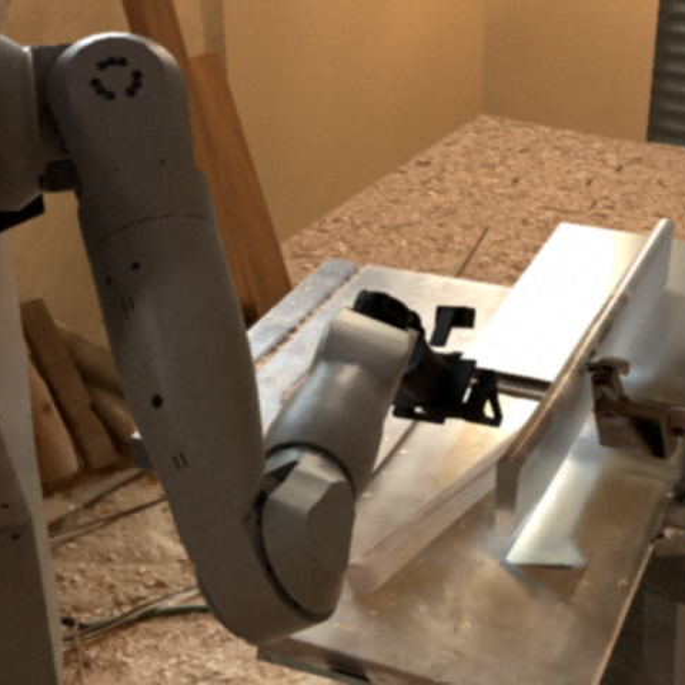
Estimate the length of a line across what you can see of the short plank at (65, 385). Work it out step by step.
Actual size ≈ 49.7 cm
Endpoints: (25, 302), (105, 468)
Size in the image = √((105 - 25)² + (468 - 302)²) = 184 px
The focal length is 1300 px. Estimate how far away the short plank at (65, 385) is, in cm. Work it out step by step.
Distance from the camera = focal length · actual size / size in the image = 1300 · 49.7 / 184 = 351.1 cm
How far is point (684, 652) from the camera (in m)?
1.76
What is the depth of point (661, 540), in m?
1.54
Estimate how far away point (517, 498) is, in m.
1.48
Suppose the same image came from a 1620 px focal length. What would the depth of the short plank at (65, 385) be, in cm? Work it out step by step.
Distance from the camera = focal length · actual size / size in the image = 1620 · 49.7 / 184 = 437.6 cm
